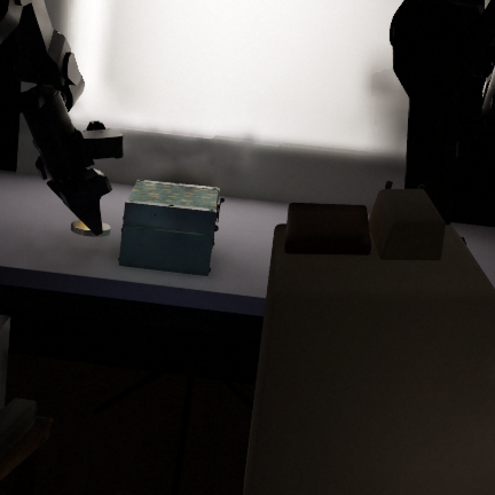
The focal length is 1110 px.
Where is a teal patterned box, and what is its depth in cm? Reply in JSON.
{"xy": [151, 235], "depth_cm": 148.0}
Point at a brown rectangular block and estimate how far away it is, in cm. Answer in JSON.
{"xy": [331, 221], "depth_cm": 84.3}
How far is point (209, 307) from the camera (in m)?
1.428
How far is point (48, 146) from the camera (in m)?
1.487
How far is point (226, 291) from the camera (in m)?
1.430
